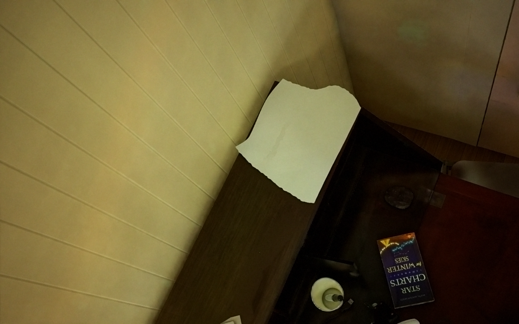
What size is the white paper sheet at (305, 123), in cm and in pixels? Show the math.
True size ≈ 31.4 cm
Edges: (271, 180), (329, 85)
Apparent size = √((329 - 271)² + (180 - 85)²) = 111 px
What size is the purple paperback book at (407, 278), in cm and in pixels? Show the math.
True size ≈ 19.3 cm
Edges: (396, 235), (414, 305)
Apparent size = √((414 - 396)² + (305 - 235)²) = 72 px
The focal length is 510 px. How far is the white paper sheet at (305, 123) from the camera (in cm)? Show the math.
Depth = focal length × true size / apparent size = 510 × 31.4 / 111 = 144.3 cm
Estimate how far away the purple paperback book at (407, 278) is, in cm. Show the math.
Depth = focal length × true size / apparent size = 510 × 19.3 / 72 = 136.7 cm
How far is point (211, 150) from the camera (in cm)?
133.5
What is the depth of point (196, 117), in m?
1.225
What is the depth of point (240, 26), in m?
1.271
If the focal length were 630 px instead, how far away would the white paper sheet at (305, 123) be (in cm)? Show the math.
Depth = focal length × true size / apparent size = 630 × 31.4 / 111 = 178.2 cm
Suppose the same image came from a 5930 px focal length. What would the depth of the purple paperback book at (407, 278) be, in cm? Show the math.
Depth = focal length × true size / apparent size = 5930 × 19.3 / 72 = 1589.6 cm
